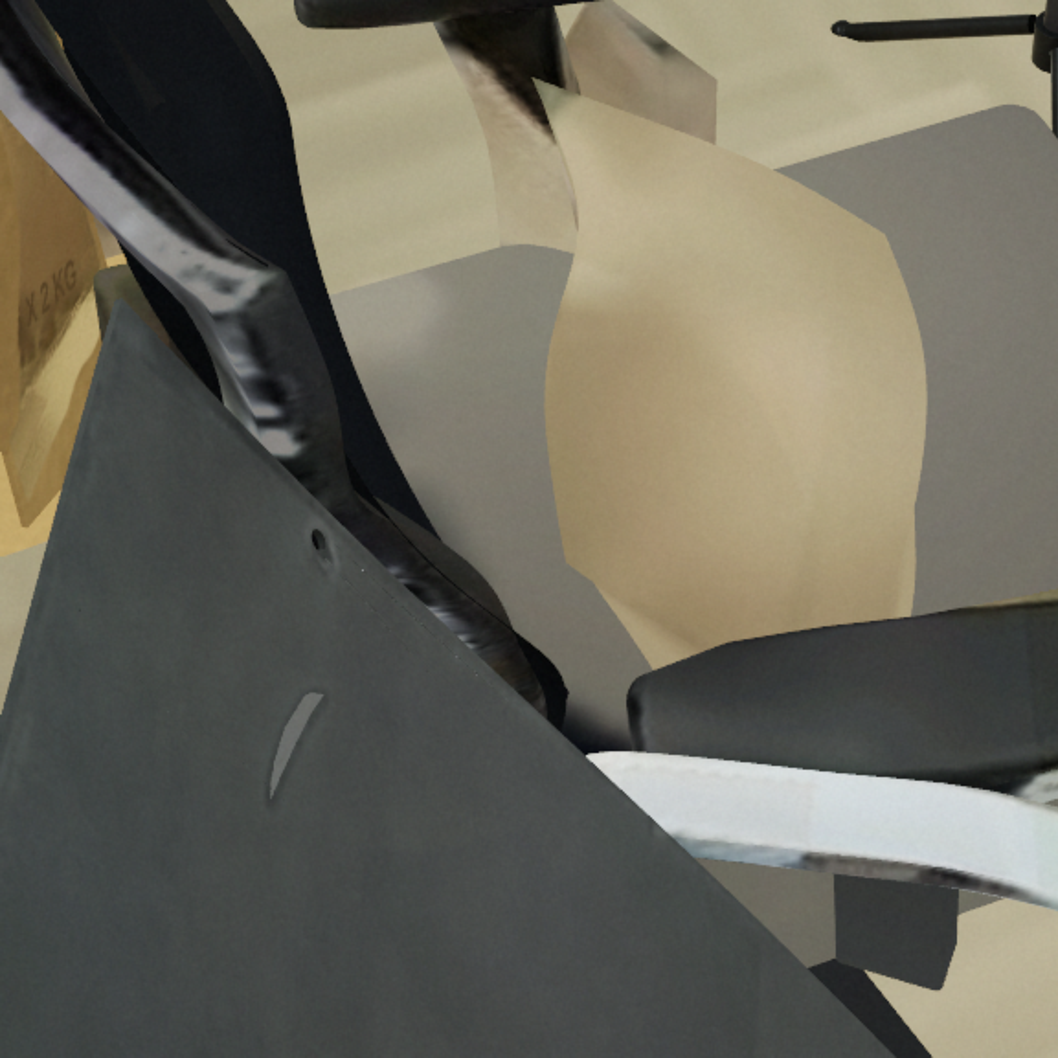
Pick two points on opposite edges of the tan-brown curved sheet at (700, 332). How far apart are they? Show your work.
Real size ≈ 18.1 cm
Edge pixels: (551, 337), (918, 325)
Size in the image = √((918 - 551)² + (337 - 325)²) = 367 px
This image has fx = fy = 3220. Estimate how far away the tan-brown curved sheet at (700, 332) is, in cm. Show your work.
Depth = focal length · real size / size in the image = 3220 · 18.1 / 367 = 158.8 cm
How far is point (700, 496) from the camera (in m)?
1.514
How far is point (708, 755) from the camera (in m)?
1.331
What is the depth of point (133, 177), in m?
1.052
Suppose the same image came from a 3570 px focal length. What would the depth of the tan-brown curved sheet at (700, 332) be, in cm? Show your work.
Depth = focal length · real size / size in the image = 3570 · 18.1 / 367 = 176.1 cm
